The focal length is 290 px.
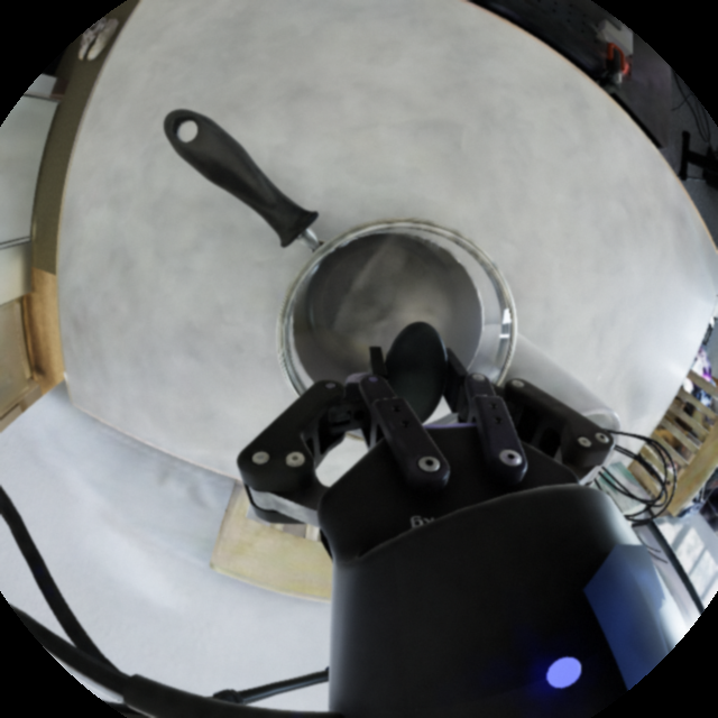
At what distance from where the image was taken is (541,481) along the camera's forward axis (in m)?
0.071

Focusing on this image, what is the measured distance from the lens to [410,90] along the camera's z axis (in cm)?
20.8

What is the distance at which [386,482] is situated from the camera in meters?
0.076

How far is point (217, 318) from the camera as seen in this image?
1.016ft

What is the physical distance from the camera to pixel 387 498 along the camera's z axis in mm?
71

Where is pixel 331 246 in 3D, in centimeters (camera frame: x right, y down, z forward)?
(-1.6, -6.7, 16.7)

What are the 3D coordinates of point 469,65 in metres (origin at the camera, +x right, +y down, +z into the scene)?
(0.120, -0.318, 0.189)

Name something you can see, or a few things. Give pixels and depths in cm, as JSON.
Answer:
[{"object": "wooden chair", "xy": [683, 414], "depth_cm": 53.1}]

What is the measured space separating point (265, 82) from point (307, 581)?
0.658 m

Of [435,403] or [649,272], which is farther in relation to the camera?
[649,272]

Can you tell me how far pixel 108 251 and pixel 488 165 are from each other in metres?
0.464

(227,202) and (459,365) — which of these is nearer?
(459,365)

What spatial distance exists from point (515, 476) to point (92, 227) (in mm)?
479

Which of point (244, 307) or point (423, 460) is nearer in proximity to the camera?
point (423, 460)

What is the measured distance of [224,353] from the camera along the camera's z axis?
0.329 meters

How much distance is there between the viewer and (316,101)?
21.4cm

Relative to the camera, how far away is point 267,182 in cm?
16.9

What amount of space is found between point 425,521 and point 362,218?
0.274 meters
